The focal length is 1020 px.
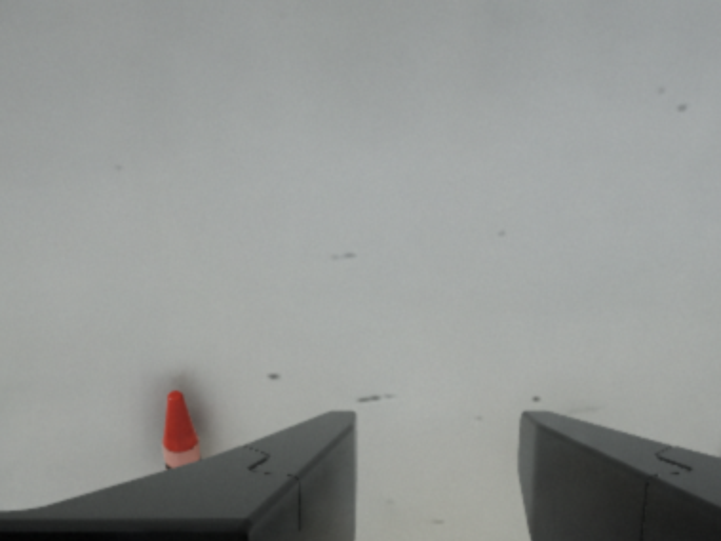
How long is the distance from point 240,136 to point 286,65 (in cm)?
1.6

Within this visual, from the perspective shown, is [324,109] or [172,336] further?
[172,336]

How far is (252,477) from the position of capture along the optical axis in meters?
0.099

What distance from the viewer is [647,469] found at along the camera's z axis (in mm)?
104

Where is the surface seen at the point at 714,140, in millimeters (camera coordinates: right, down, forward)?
(62, -23, 179)

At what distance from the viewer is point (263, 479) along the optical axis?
0.099 m

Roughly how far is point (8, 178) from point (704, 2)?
0.124m

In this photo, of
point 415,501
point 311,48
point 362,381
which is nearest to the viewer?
point 311,48

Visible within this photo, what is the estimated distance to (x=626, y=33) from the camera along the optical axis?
16.8 cm

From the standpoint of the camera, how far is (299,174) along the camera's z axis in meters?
0.185

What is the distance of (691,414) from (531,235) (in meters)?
0.061

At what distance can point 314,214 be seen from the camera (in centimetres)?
19.0

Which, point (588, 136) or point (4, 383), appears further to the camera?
point (4, 383)

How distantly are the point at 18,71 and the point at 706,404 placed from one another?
153mm

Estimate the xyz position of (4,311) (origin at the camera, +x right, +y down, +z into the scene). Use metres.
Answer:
(-0.071, 0.008, 0.206)

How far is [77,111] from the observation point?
0.585 feet

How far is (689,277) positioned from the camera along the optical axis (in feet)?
0.649
